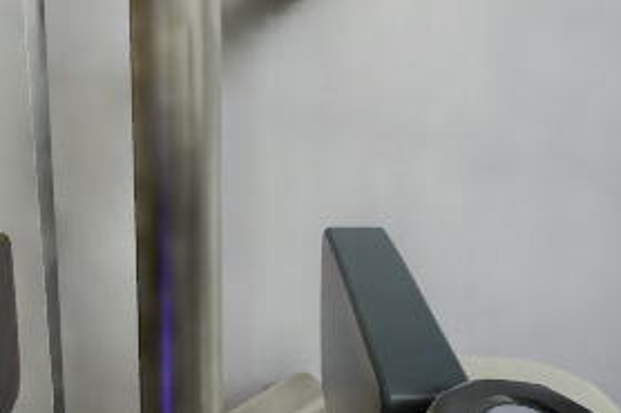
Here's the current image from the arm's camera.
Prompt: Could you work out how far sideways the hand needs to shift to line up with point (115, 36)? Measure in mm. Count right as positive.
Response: -14

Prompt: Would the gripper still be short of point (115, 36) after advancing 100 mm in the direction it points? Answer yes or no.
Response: No

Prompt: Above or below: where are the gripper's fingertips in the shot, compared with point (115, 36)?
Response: Below

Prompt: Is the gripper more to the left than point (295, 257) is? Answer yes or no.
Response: Yes

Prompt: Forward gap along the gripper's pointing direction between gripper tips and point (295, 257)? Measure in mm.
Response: 38

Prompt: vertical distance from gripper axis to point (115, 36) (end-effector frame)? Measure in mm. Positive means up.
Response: 25

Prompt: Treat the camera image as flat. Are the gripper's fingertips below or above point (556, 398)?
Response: Above

